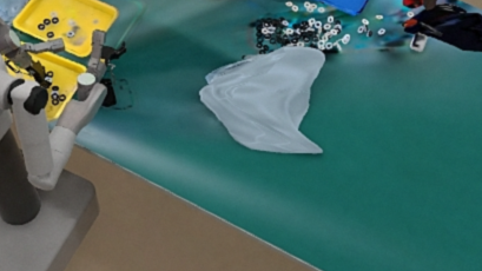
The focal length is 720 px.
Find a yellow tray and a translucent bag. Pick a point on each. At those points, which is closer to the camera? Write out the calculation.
Yellow tray: at (71, 15), depth ≈ 277.6 cm
Translucent bag: at (266, 88), depth ≈ 250.1 cm
Comparison: 250.1 < 277.6
Closer to the camera: translucent bag
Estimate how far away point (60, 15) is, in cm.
277.4
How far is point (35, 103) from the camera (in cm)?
202.4
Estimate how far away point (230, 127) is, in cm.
251.4
